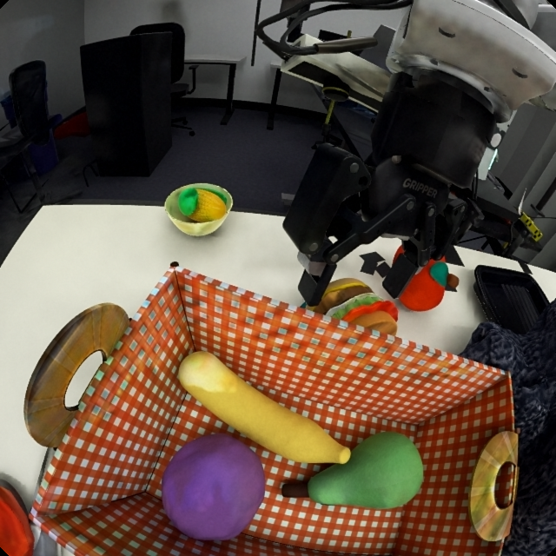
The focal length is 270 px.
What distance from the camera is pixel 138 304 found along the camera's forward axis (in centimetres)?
24.3

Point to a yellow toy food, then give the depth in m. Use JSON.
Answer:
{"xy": [203, 201], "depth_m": 0.273}

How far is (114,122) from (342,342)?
6.328ft

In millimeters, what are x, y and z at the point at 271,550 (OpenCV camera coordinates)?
(-5, 192, 117)

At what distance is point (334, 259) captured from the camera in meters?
0.154

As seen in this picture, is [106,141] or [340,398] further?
[106,141]

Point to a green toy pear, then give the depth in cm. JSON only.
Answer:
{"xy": [385, 454], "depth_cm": 14.0}

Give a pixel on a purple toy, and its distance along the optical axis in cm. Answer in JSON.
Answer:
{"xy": [231, 483], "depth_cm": 11.7}

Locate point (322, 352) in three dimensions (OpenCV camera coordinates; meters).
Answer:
(0.029, 0.048, 0.168)

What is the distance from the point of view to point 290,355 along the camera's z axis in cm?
17.7

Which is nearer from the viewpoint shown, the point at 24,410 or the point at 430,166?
the point at 24,410

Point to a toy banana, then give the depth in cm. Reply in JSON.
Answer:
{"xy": [253, 407], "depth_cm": 17.0}

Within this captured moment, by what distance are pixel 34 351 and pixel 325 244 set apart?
0.292 metres

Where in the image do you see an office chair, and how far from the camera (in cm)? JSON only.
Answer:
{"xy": [34, 109], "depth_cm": 76.5}

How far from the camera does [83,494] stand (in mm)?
84

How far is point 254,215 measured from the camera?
35.4 centimetres

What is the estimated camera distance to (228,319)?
0.555ft

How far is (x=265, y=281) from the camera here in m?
0.288

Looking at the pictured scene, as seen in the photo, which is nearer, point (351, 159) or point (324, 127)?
point (351, 159)

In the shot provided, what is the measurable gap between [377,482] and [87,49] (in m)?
2.075

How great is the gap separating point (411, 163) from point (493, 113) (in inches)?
2.86

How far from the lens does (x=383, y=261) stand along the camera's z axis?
34.0cm
